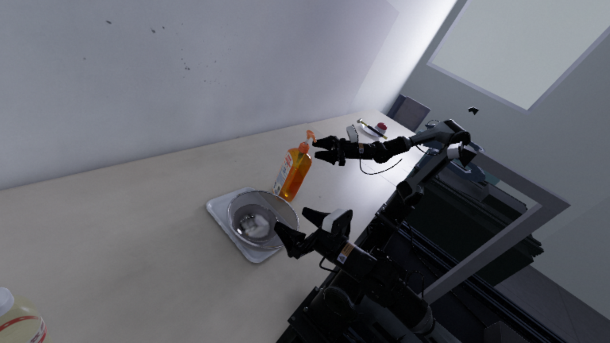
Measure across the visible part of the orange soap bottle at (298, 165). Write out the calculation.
Real size ≈ 9.5 cm
Opposite edges: (284, 159), (308, 170)
Apparent size = √((308 − 284)² + (170 − 159)²) = 26 px
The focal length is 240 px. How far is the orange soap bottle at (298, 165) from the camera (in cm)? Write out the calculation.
Depth = focal length × real size ÷ apparent size = 240 × 9.5 ÷ 26 = 87.7 cm
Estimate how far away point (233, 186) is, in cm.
87.4
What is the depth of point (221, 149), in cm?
101.3
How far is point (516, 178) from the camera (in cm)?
54.6
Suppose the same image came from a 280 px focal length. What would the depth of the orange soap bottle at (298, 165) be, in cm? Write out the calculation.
Depth = focal length × real size ÷ apparent size = 280 × 9.5 ÷ 26 = 102.3 cm
